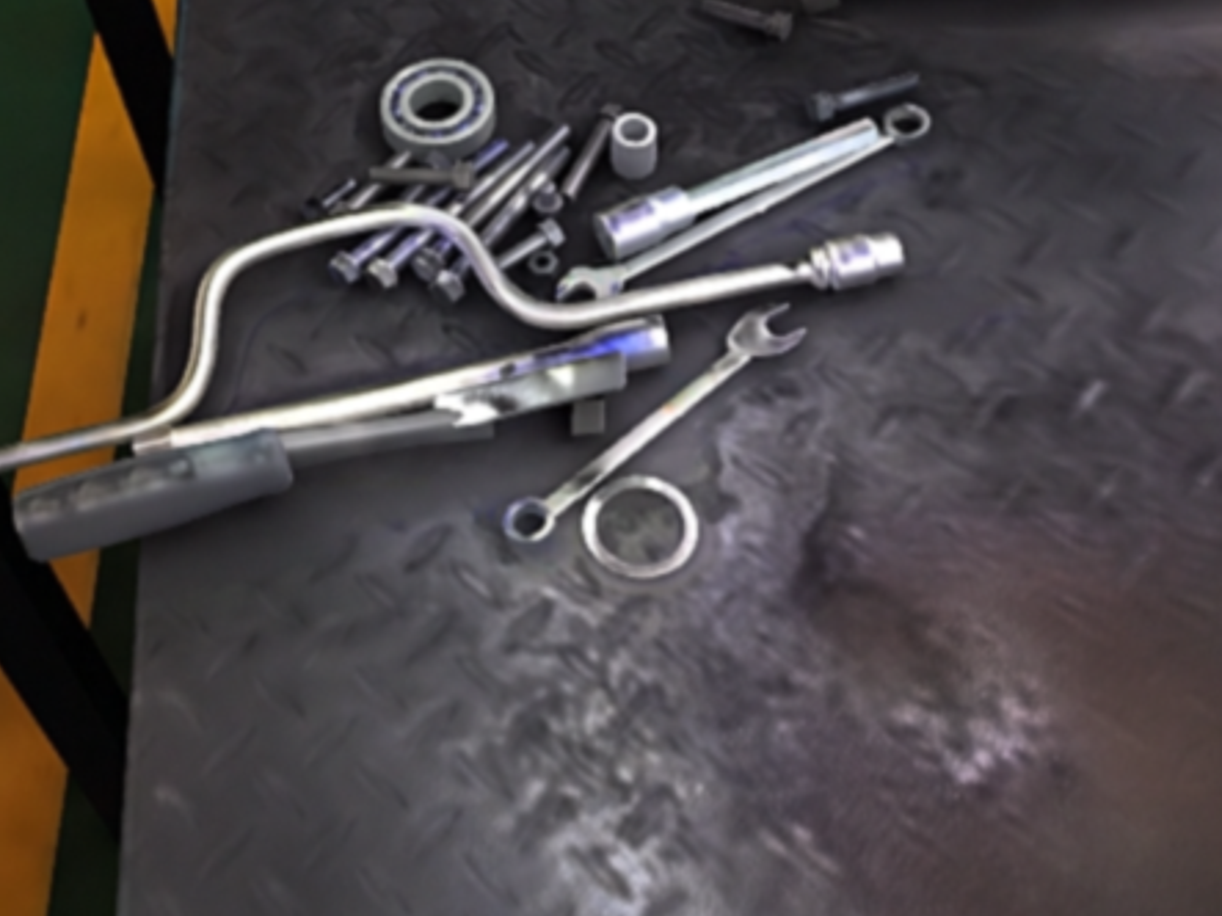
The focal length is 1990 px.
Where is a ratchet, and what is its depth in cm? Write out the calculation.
Position in the image: (56, 514)
Edge pixels: (17, 522), (625, 381)
Span in pixels = sqrt((625 - 17)^2 + (522 - 381)^2) = 624 px
True span ≈ 24.3 cm
Distance = focal length * true span / span in pixels = 1990 * 24.3 / 624 = 77.5 cm
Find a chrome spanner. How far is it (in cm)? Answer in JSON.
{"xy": [754, 337], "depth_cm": 82.1}
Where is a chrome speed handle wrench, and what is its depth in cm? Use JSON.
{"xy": [862, 266], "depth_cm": 82.4}
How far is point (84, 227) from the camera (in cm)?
182.7
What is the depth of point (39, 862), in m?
1.464
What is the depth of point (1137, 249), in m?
0.839
